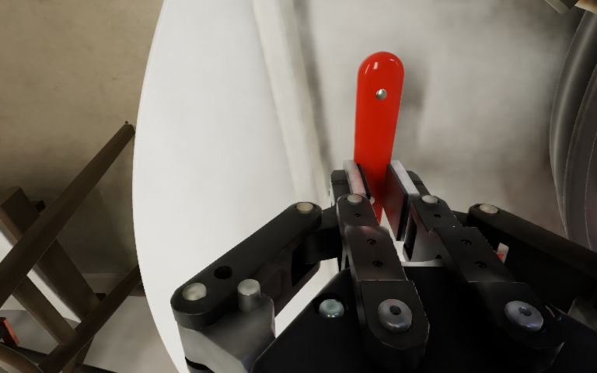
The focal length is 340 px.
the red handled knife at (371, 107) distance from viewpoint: 0.14 m
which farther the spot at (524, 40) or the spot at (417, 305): the spot at (524, 40)
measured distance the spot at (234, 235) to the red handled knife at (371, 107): 0.14 m
